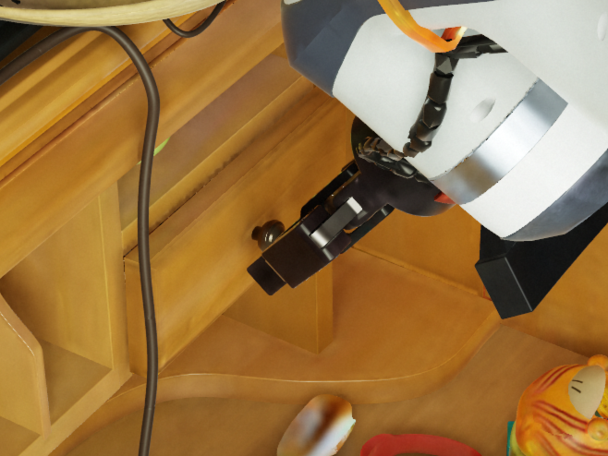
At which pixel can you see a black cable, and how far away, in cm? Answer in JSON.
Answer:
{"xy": [149, 398], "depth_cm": 130.7}

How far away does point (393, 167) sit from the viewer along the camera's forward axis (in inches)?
51.55

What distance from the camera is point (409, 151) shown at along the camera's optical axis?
1176 mm

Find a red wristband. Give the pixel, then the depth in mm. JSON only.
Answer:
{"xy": [452, 448], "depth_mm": 1598}

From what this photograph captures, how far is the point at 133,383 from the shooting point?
1.638 meters

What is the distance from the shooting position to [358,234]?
1389 millimetres

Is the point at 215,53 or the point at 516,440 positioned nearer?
the point at 215,53

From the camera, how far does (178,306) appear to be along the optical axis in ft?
4.683

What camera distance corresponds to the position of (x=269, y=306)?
1.661m

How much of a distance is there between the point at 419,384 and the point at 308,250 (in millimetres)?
317

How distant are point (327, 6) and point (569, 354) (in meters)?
0.600

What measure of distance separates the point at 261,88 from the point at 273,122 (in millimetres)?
22

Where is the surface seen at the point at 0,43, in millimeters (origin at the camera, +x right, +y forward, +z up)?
(-146, 1207, 89)

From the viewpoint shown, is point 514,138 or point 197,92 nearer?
point 514,138

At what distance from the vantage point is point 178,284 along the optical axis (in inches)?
55.85

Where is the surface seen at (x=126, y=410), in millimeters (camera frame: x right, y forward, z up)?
(-117, 1640, -120)

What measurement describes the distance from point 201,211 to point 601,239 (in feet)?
1.041

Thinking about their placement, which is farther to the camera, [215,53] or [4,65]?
[215,53]

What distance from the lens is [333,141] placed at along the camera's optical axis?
1.526 metres

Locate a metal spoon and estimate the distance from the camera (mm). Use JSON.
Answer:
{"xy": [303, 444], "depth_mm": 1615}
